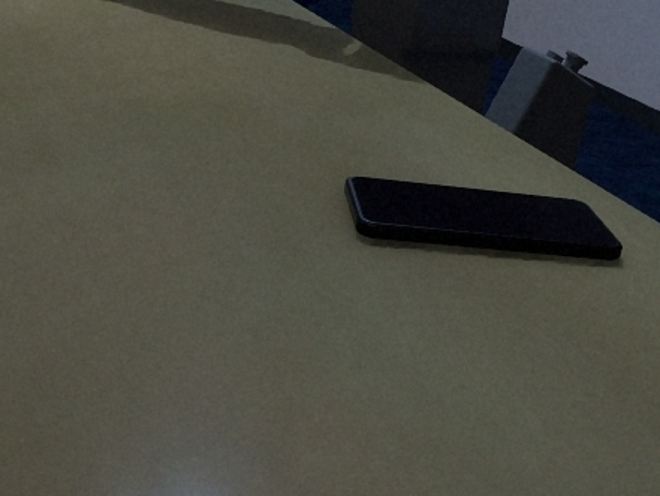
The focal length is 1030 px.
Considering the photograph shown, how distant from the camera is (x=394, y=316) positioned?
1.593ft

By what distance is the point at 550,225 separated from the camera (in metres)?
0.598

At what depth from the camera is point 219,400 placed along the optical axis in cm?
40.1

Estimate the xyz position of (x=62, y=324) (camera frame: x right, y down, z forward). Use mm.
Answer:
(-111, 31, 436)

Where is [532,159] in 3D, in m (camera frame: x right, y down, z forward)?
(0.147, -0.064, 0.744)

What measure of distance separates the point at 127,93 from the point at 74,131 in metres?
0.099

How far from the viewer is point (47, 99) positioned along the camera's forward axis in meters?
0.706

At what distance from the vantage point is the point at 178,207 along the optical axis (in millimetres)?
567

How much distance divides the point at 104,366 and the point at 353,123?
1.280 feet

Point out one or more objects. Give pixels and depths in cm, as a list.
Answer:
- black phone [395, 212]: 58.1 cm

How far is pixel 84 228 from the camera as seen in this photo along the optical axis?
52.5cm

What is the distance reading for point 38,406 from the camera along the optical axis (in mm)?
381

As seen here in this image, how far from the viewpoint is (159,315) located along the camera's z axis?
17.91 inches
